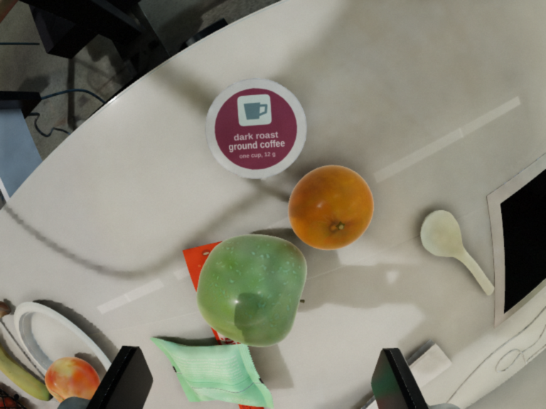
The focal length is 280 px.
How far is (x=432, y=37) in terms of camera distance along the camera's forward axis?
158 mm

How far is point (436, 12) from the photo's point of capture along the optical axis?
15.2 cm

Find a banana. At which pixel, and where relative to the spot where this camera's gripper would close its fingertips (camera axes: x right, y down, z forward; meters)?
(13, 373), offset (-0.377, 0.192, 0.129)

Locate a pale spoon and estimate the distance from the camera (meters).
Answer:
[439, 241], 0.201 meters

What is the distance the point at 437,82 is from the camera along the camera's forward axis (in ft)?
0.55

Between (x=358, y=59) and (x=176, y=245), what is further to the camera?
(x=176, y=245)

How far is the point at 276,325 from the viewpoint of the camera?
14.2 cm

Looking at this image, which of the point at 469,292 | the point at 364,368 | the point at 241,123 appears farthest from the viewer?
the point at 364,368

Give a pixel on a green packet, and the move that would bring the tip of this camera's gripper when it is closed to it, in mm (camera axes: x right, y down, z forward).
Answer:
(209, 373), offset (-48, 84, 100)

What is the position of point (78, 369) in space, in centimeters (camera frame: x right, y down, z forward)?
(-20.3, 17.3, 20.8)

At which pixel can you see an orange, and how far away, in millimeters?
[333, 213], 147 millimeters

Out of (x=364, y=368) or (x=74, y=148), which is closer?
(x=74, y=148)

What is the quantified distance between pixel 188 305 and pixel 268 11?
0.23 meters

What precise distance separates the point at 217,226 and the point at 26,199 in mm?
185

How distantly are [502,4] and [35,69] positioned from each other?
5.172 ft

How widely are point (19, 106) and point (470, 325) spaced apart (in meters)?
0.71

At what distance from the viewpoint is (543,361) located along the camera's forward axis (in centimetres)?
26.7

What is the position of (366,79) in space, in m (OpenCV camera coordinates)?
(0.063, -0.084, 0.169)

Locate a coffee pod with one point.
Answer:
(242,137)

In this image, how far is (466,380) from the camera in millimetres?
270

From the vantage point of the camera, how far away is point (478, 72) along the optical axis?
0.17 m

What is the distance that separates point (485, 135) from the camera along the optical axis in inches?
7.09

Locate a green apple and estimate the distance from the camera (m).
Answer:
[242, 310], 0.139 m
